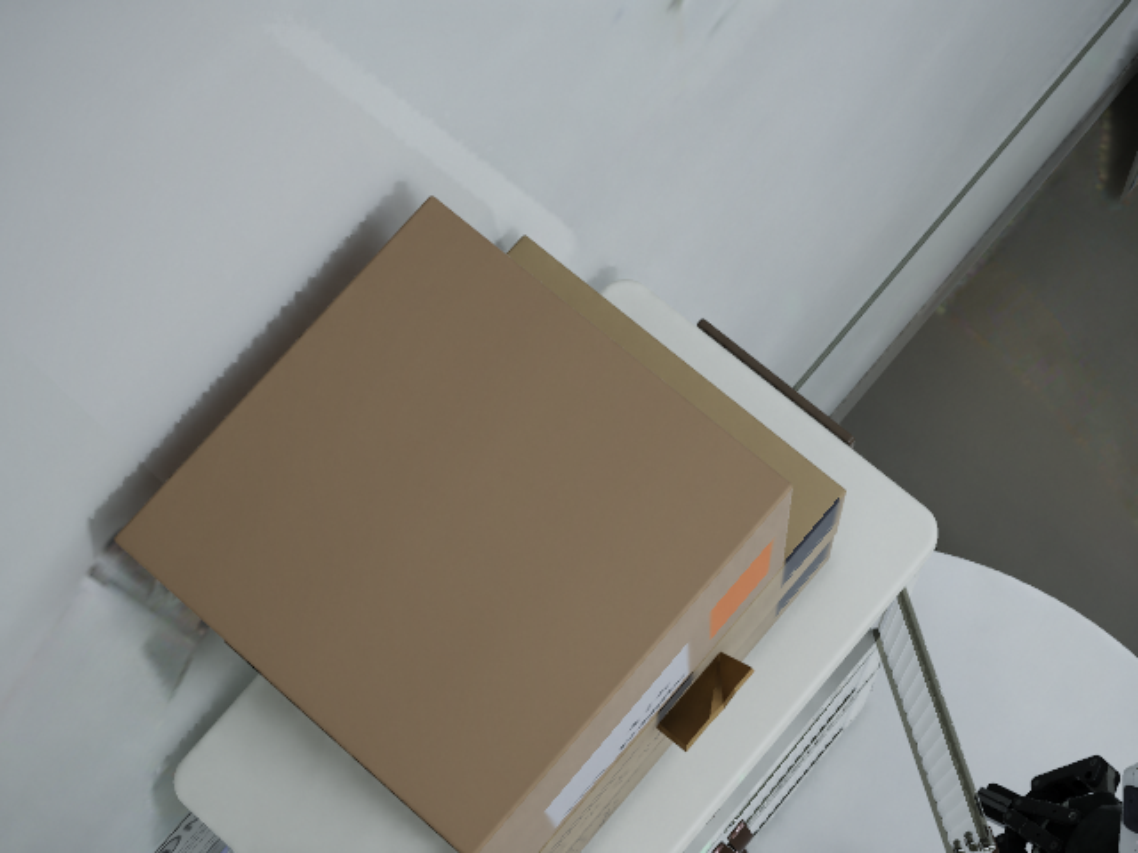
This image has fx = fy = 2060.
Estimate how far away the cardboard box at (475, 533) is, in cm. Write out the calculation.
True size ≈ 27.4 cm
Endpoints: (280, 357), (664, 703)
Size in pixels = √((664 - 280)² + (703 - 357)²) = 517 px
Distance = focal length × true size / size in pixels = 2060 × 27.4 / 517 = 109.2 cm
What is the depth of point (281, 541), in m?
1.012
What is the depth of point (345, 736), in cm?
98.4
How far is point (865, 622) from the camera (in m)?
1.376
